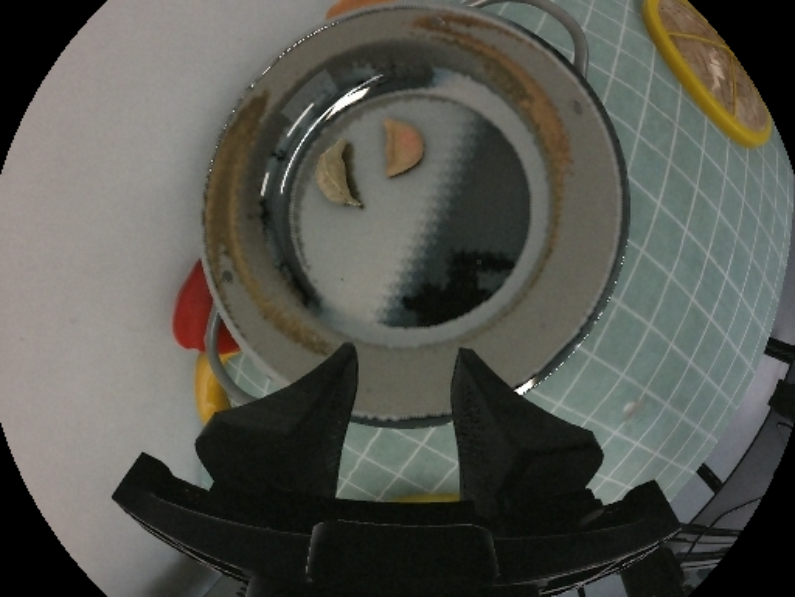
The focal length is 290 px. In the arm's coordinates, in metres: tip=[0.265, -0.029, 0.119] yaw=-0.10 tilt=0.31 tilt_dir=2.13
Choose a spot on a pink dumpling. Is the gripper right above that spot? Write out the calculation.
Pink dumpling: at (407, 140)
Going straight down, the gripper lands at: (430, 317)
Offset right in the image: about -0.021 m
Offset up in the image: about 0.129 m
Image right, in the arm's axes = (cos(yaw), sin(yaw)) = (cos(-0.10), sin(-0.10)) = (0.995, -0.100)
Image up, in the arm's axes = (-sin(yaw), cos(yaw)) = (0.100, 0.995)
Move = offset right * image right + offset up * image up = -0.021 * (0.995, -0.100) + 0.129 * (0.100, 0.995) = (-0.008, 0.130) m
New position = tip + move = (0.265, -0.029) + (-0.008, 0.130) = (0.257, 0.101) m
Distance to move = sqrt((-0.008)^2 + 0.130^2) = 0.130 m
Lined up (within 0.02 m)? 0.130 >= 0.02, so no
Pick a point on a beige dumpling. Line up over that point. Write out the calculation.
Beige dumpling: at (336, 188)
Going straight down, the gripper lands at: (430, 317)
Offset right in the image: about -0.069 m
Offset up in the image: about 0.091 m
Image right, in the arm's axes = (cos(yaw), sin(yaw)) = (cos(-0.10), sin(-0.10)) = (0.995, -0.100)
Image up, in the arm's axes = (-sin(yaw), cos(yaw)) = (0.100, 0.995)
Move = offset right * image right + offset up * image up = -0.069 * (0.995, -0.100) + 0.091 * (0.100, 0.995) = (-0.060, 0.097) m
New position = tip + move = (0.265, -0.029) + (-0.060, 0.097) = (0.205, 0.068) m
Distance to move = sqrt((-0.060)^2 + 0.097^2) = 0.114 m
Lined up to begin with (within 0.02 m)? 0.114 >= 0.02, so no
